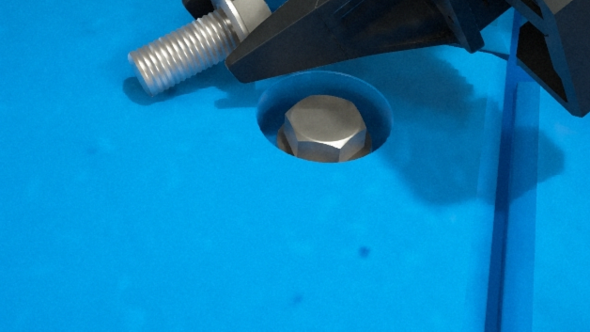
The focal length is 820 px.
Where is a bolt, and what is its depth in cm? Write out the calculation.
Location: (324, 116)
Endpoints: (283, 128), (366, 128)
Span in the image = 366 − 283 = 83 px
Physical span ≈ 2.8 cm
Depth = focal length × physical span ÷ span in the image = 820 × 2.8 ÷ 83 = 27.7 cm
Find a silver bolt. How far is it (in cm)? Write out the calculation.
Location: (154, 64)
Endpoints: (174, 31), (196, 74)
Span in the image = √((196 − 174)² + (74 − 31)²) = 48 px
Physical span ≈ 1.6 cm
Depth = focal length × physical span ÷ span in the image = 820 × 1.6 ÷ 48 = 27.3 cm
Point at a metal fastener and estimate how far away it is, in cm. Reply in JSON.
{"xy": [225, 1], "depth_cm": 25.7}
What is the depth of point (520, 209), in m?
0.253
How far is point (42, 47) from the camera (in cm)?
28.1
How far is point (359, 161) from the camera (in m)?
0.256
